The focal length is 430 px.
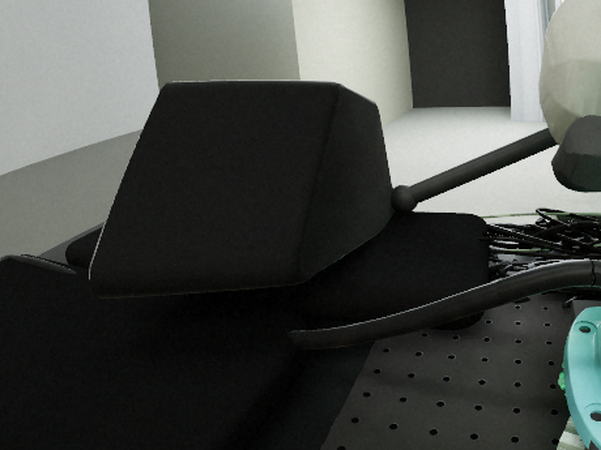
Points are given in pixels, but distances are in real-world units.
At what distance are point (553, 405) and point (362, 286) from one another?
0.177 m

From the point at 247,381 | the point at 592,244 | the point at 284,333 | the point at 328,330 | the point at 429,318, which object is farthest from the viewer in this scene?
the point at 592,244

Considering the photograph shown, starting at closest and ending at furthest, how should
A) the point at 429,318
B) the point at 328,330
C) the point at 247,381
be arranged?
1. the point at 429,318
2. the point at 247,381
3. the point at 328,330

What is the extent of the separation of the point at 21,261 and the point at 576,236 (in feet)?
2.385

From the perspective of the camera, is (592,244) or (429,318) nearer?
(429,318)

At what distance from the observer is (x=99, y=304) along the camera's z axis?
0.396 m

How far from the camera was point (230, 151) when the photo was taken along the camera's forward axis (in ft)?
1.035

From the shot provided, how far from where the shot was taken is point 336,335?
288 mm

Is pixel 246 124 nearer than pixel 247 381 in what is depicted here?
No

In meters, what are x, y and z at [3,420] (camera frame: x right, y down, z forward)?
(-0.214, 0.140, 0.238)

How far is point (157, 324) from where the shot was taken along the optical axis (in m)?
0.354

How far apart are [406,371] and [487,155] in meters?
0.256

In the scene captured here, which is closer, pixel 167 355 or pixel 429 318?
pixel 429 318

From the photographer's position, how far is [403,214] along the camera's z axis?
48.9cm

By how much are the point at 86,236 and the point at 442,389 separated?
0.515m

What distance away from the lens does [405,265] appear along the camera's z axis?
0.371m

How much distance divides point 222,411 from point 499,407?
0.175 metres

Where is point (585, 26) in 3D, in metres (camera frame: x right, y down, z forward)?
(0.232, -0.163, 0.274)

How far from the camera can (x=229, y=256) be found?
0.930 feet

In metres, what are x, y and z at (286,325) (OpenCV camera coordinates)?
(-0.011, 0.078, 0.332)

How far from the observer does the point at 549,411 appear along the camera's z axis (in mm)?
225

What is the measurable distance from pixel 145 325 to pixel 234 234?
0.137 meters

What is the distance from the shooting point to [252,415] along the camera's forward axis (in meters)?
0.257
